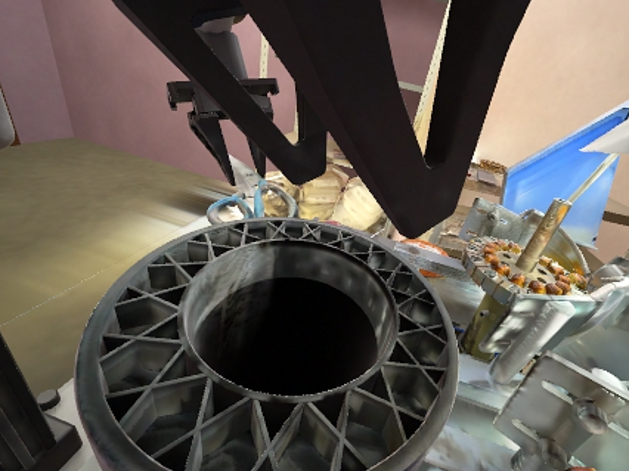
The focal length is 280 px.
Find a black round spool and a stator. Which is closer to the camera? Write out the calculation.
Black round spool: pixel (200, 418), depth ≈ 8.7 cm
Stator: pixel (493, 269), depth ≈ 30.2 cm
Comparison: 8.7 < 30.2
Answer: black round spool
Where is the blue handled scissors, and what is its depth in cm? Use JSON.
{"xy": [241, 172], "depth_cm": 33.8}
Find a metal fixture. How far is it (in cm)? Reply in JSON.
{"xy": [520, 340], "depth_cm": 23.5}
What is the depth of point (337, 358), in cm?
21.1
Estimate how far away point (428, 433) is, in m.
0.096
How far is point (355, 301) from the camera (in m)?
0.186
